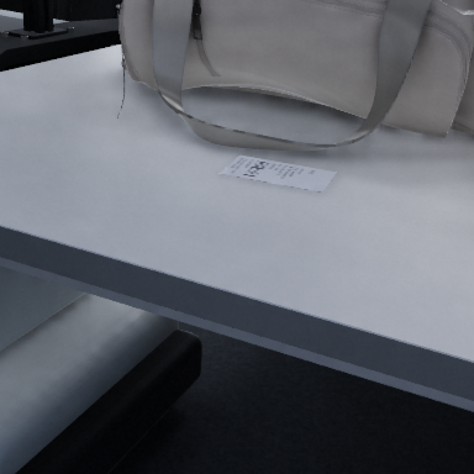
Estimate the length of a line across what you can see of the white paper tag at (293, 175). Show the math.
Actual size: about 9.1 cm
Endpoints: (228, 164), (330, 182)
Size in the image = sqrt((330 - 228)^2 + (182 - 164)^2) = 104 px
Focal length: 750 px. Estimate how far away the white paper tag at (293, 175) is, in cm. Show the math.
Distance from the camera = focal length * actual size / size in the image = 750 * 9.1 / 104 = 65.6 cm
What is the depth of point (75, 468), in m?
1.16
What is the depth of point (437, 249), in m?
0.53
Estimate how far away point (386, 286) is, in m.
0.47
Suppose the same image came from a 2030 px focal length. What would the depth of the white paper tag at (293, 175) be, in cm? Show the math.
Distance from the camera = focal length * actual size / size in the image = 2030 * 9.1 / 104 = 177.6 cm
